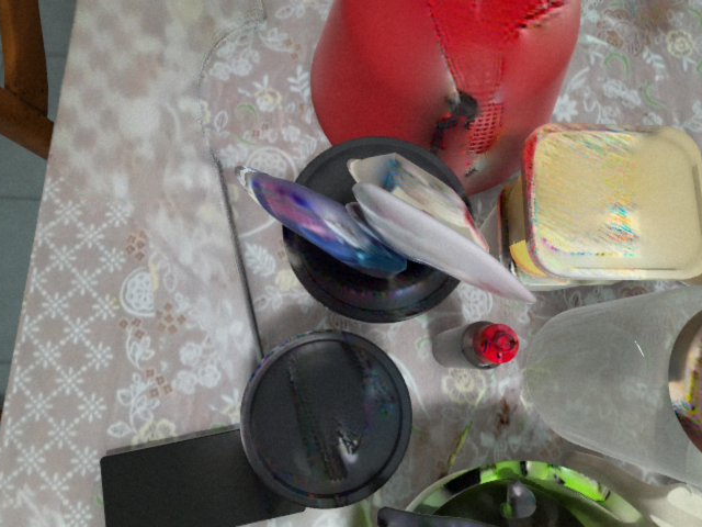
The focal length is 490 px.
Tell me how far into the scene pixel (318,188) sits, measured from the camera. [cm]
Answer:
34.1
Using depth, how far is the wooden chair seen at (24,70) from pixel (146,525)? [cm]
Answer:
45.9
Is the wooden chair seen at (24,70) at less than 80 centimetres from the camera? (Y/N)
Answer:
Y
Which of these is closer to the viewer: pixel (385,313) or pixel (146,525)?
Answer:
pixel (385,313)
Pick the nearer of pixel (420,93) and pixel (695,524).
Answer:
pixel (695,524)
What's the depth of pixel (620,525) in this frame? [cm]
Answer:
33.7
